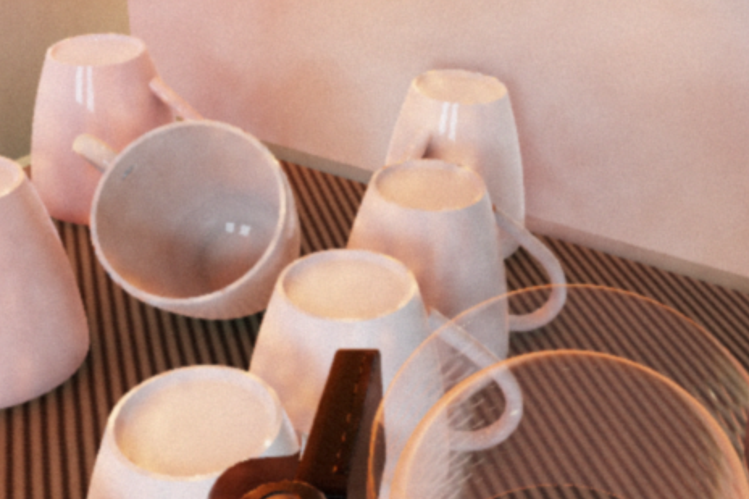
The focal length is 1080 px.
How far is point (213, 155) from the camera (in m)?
0.465
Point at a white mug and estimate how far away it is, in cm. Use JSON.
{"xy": [207, 244], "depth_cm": 49.8}
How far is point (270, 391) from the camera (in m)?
0.317
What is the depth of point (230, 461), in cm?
29.7
